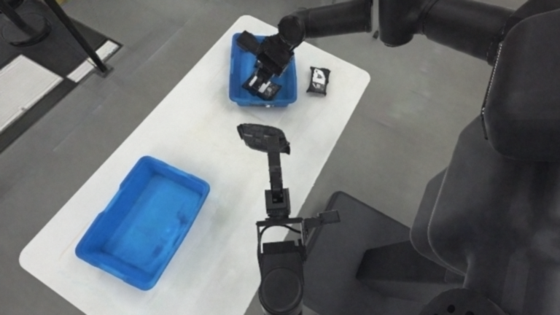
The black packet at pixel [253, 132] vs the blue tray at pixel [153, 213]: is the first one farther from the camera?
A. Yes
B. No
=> B
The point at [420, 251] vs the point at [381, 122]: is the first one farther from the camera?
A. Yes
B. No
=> B
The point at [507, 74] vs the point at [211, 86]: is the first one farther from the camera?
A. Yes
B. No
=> B
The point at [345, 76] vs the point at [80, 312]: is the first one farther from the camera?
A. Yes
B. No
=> B
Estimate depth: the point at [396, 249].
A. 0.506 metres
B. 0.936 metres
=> B
